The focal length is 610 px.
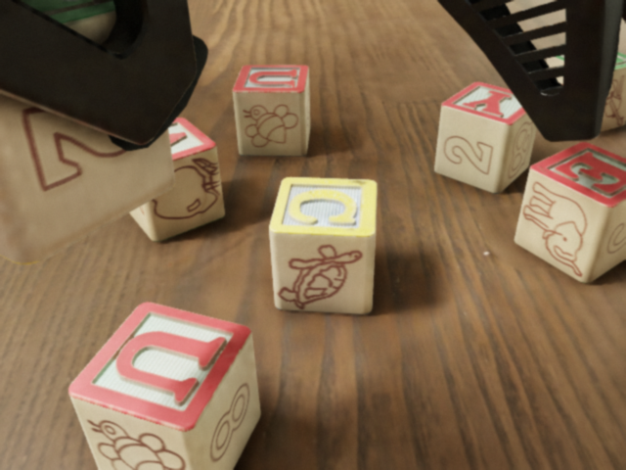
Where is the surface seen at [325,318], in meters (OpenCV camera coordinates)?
(0.004, 0.025, 0.184)

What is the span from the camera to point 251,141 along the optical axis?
0.860 feet

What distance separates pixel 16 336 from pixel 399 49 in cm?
28.0

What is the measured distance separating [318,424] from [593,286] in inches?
4.00

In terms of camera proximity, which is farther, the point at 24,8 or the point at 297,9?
the point at 297,9

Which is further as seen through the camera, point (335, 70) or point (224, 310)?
point (335, 70)

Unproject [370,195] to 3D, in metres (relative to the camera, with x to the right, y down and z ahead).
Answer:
(0.017, -0.012, 0.183)

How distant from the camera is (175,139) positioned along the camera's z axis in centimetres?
21.5

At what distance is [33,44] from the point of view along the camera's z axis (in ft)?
0.214

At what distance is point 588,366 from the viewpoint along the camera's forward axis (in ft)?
0.548

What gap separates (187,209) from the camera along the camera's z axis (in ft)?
0.710

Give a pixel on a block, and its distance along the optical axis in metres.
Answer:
(319, 248), 0.171 metres

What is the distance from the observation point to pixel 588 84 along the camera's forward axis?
0.150 meters

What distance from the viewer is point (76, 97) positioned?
0.073m

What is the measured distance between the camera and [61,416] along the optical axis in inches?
6.18

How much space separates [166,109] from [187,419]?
2.44 inches

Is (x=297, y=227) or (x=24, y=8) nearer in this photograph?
(x=24, y=8)

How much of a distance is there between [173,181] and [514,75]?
0.350 feet
